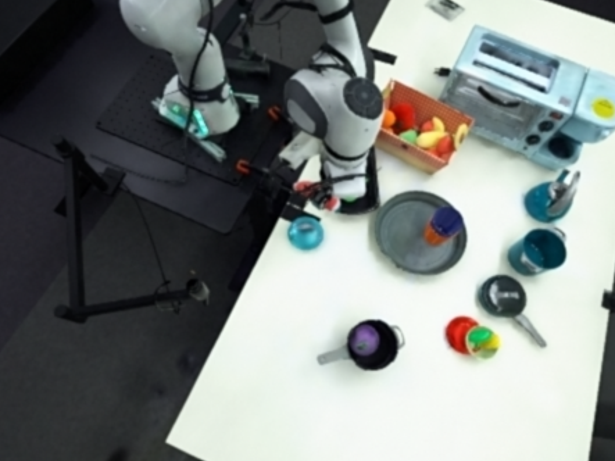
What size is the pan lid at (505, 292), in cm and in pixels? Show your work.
Actual size ≈ 10.8 cm
Edge pixels: (505, 274), (505, 316)
Size in the image = 316 − 274 = 42 px
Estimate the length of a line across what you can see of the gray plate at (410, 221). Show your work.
Actual size ≈ 25.1 cm
Edge pixels: (379, 212), (463, 254)
Size in the image = √((463 − 379)² + (254 − 212)²) = 94 px
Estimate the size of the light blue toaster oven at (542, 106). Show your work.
Actual size ≈ 43.0 cm
Edge pixels: (451, 70), (611, 134)
Size in the image = √((611 − 451)² + (134 − 70)²) = 172 px
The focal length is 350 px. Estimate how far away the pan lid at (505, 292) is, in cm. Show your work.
Distance from the camera = focal length × actual size ÷ size in the image = 350 × 10.8 ÷ 42 = 90.0 cm
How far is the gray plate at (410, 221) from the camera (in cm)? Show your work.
Distance from the camera = focal length × actual size ÷ size in the image = 350 × 25.1 ÷ 94 = 93.5 cm
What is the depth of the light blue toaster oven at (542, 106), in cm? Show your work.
Distance from the camera = focal length × actual size ÷ size in the image = 350 × 43.0 ÷ 172 = 87.5 cm
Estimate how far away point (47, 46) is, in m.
1.079
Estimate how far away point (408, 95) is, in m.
1.043
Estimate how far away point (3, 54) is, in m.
0.977
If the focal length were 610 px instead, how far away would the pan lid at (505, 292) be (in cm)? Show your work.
Distance from the camera = focal length × actual size ÷ size in the image = 610 × 10.8 ÷ 42 = 156.9 cm
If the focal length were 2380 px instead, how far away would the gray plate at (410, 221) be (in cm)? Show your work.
Distance from the camera = focal length × actual size ÷ size in the image = 2380 × 25.1 ÷ 94 = 635.5 cm
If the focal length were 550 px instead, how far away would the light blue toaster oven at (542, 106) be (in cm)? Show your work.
Distance from the camera = focal length × actual size ÷ size in the image = 550 × 43.0 ÷ 172 = 137.5 cm
